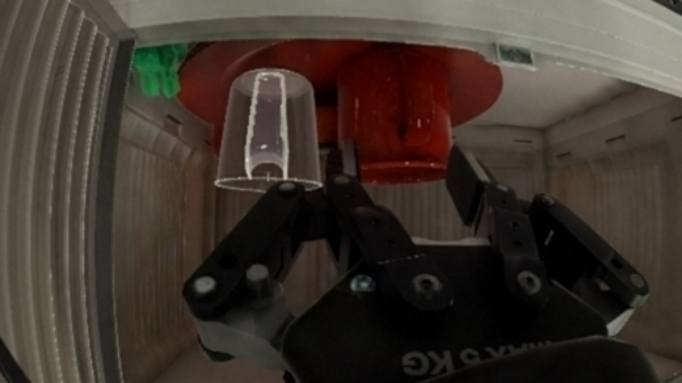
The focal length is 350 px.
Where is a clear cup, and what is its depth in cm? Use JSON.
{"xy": [265, 158], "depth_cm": 22.4}
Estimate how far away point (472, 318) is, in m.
0.070
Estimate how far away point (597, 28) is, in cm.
13.8
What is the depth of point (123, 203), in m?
0.217
